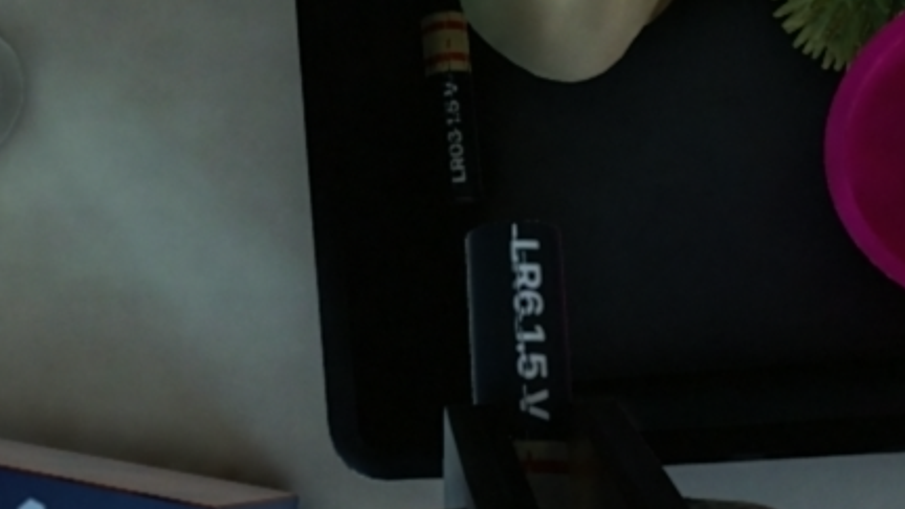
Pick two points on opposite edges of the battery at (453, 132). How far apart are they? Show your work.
Physical size: about 4.4 cm
Opposite edges: (441, 6), (460, 205)
Apparent size = sqrt((460 - 441)^2 + (205 - 6)^2) = 200 px
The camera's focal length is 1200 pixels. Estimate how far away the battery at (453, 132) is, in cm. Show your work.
Depth = focal length * physical size / apparent size = 1200 * 4.4 / 200 = 26.4 cm
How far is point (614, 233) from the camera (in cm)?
25.7
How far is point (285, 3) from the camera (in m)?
0.293
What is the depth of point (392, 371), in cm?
23.7
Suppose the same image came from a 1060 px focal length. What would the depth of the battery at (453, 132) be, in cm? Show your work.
Depth = focal length * physical size / apparent size = 1060 * 4.4 / 200 = 23.3 cm
